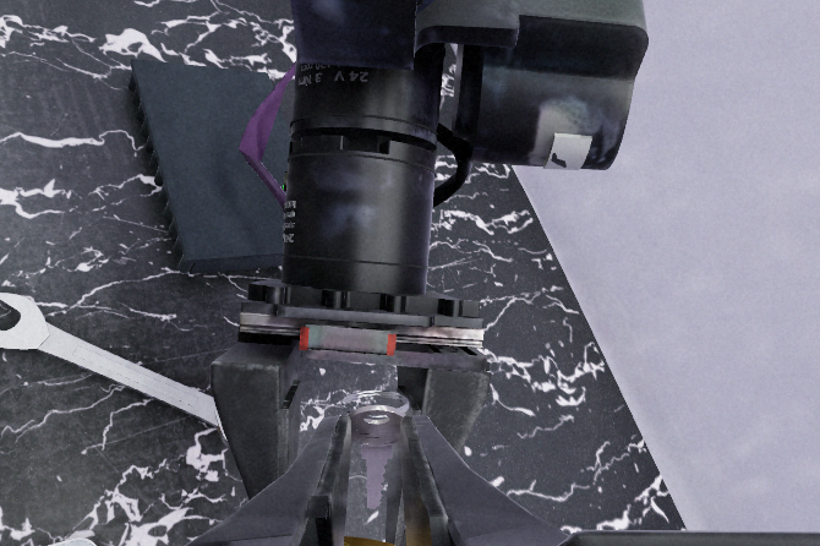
the silver wrench at (152, 382) along-axis offset from the jaw tips (cm)	14.6
fingertip-to-silver wrench at (152, 382) lateral offset (cm)	13.6 to the left
